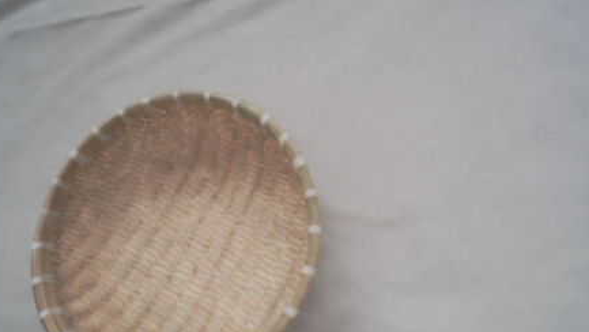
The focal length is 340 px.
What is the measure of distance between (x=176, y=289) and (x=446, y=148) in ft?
1.091

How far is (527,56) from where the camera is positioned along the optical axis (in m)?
0.403

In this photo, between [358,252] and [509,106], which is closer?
[358,252]

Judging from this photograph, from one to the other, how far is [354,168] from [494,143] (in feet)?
0.496

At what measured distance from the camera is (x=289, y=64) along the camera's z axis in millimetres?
452

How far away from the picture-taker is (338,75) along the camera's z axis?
433 millimetres

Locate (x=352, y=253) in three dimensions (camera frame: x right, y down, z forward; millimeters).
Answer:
(61, 92, 358)

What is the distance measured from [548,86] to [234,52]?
384 millimetres

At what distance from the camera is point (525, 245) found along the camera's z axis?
0.332 metres

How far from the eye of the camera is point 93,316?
0.336m

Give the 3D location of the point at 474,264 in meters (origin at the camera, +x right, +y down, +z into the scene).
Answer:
(0.173, 0.095, 0.333)

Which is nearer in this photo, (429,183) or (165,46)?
(429,183)

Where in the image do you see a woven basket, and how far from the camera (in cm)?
(219, 108), 35.1 cm

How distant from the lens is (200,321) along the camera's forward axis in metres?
0.348

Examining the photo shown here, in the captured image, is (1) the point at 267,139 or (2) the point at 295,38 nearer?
(1) the point at 267,139

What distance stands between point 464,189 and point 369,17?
10.11 inches

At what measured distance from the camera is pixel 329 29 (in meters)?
0.462

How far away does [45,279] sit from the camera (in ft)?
1.030
